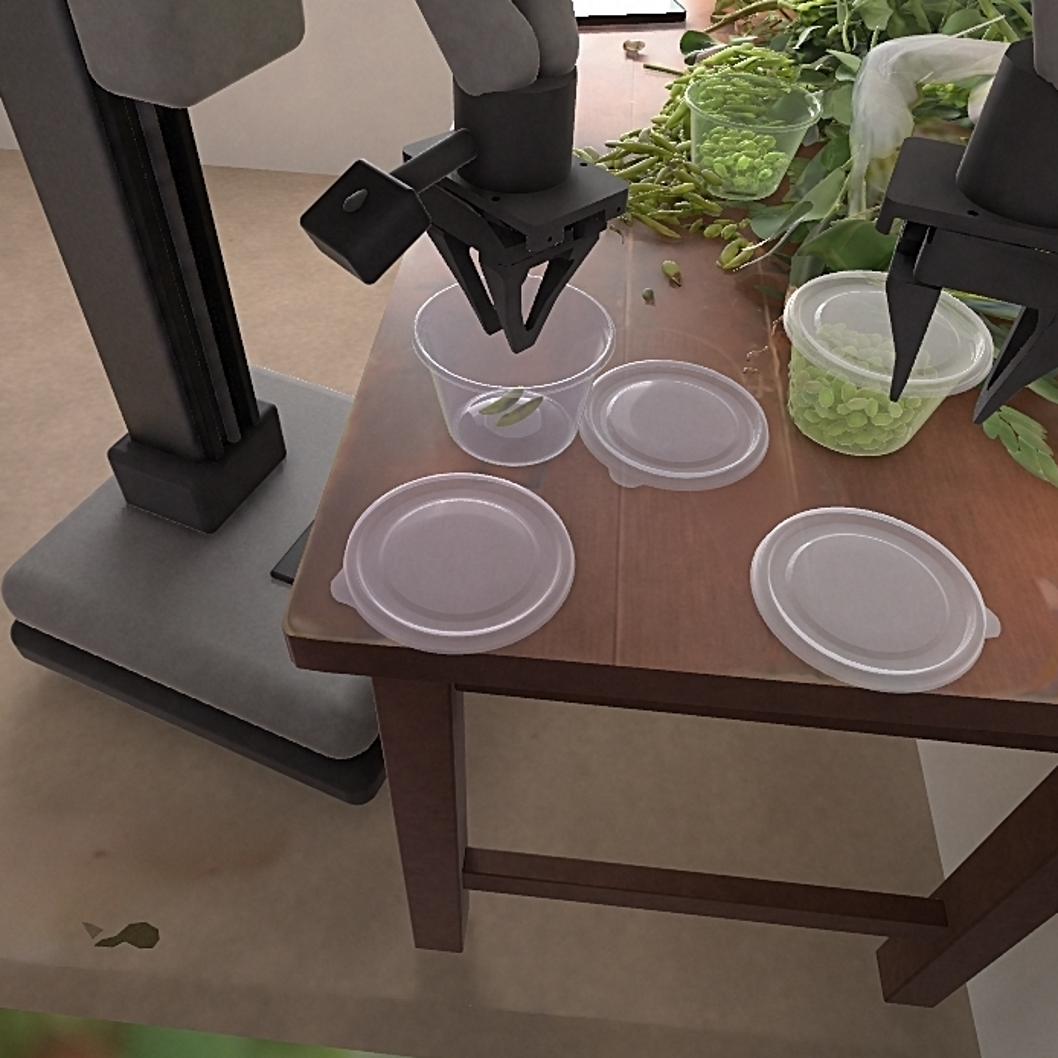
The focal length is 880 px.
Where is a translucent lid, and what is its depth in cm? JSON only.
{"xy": [400, 564], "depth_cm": 46.6}
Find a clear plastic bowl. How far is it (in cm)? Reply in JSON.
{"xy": [767, 122], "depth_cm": 79.5}
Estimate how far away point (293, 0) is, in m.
0.682
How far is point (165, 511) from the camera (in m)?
1.015
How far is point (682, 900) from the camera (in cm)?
76.7
